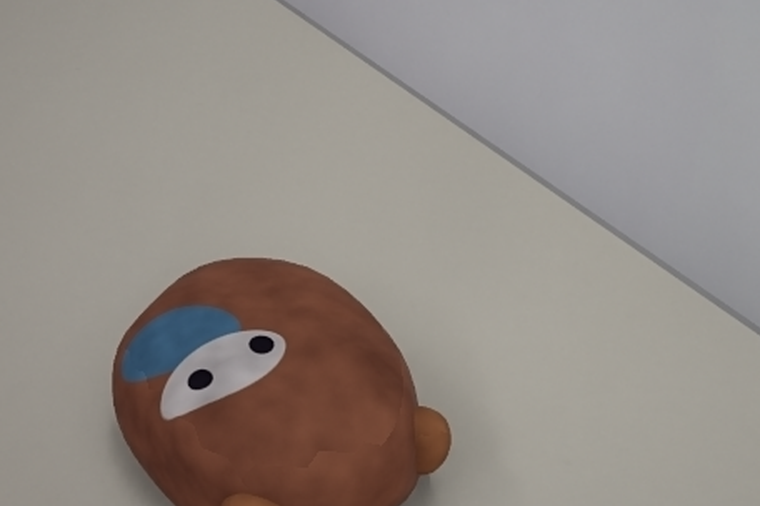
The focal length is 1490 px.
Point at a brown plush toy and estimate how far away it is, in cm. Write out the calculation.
Location: (330, 436)
Opposite edges: (163, 492), (377, 321)
Size in pixels = √((377 − 163)² + (492 − 321)²) = 274 px
True size ≈ 7.3 cm
Distance = focal length × true size ÷ size in pixels = 1490 × 7.3 ÷ 274 = 39.7 cm
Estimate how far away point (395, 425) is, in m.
0.384
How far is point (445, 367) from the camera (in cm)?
46.4
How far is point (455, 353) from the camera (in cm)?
47.0
